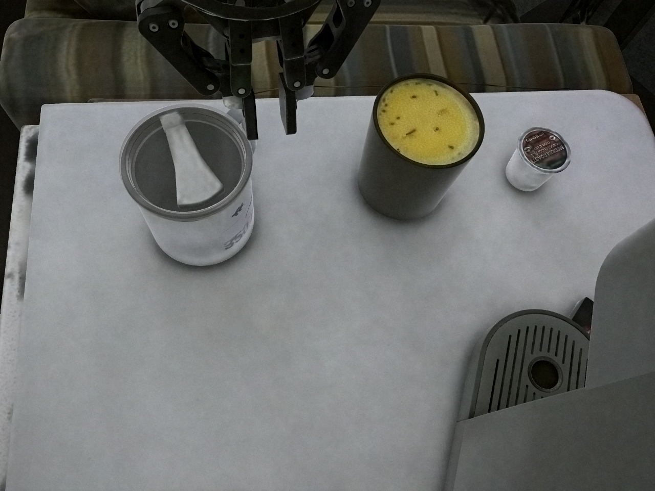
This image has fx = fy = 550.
<question>Along whichever side is longest, how long is the candle jar? Use a full sentence.</question>
<answer>From one end to the other, the candle jar is roughly 12.6 cm.</answer>
<question>Determine the physical width of the candle jar. Use a full sentence.</question>
<answer>Side to side, the width of the candle jar is about 8.3 cm.</answer>
<question>How far is the coffee pod from me, looking through this camera? Use a full sentence.</question>
<answer>The depth of the coffee pod is 49.1 cm.</answer>
